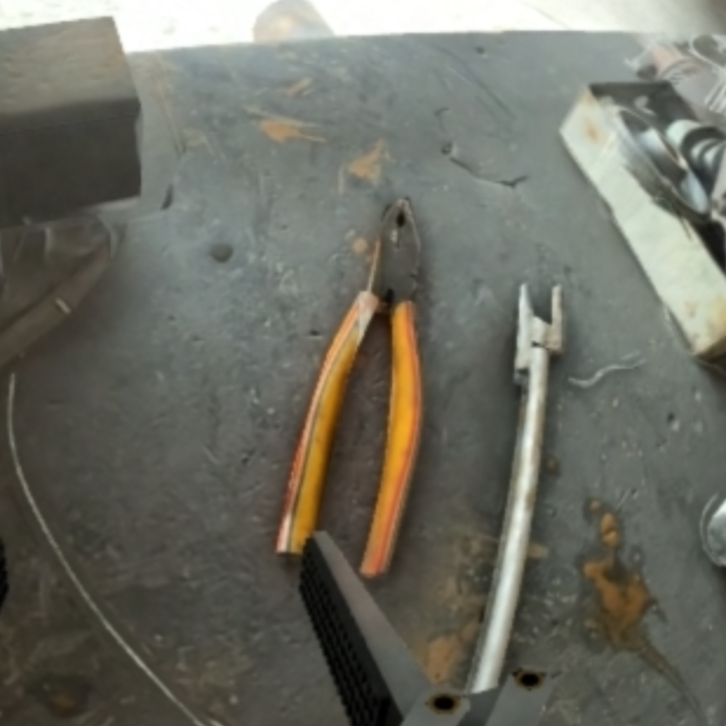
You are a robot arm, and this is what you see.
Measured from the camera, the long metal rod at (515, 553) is 30 cm away.
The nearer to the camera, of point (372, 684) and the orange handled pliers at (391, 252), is point (372, 684).
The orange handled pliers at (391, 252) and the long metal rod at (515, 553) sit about 18 cm from each other.
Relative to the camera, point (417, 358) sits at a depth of 33 cm.
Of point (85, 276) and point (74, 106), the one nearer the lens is point (74, 106).
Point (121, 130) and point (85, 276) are 10 cm apart.
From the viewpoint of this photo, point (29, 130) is 19 cm away.
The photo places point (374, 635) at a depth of 14 cm.
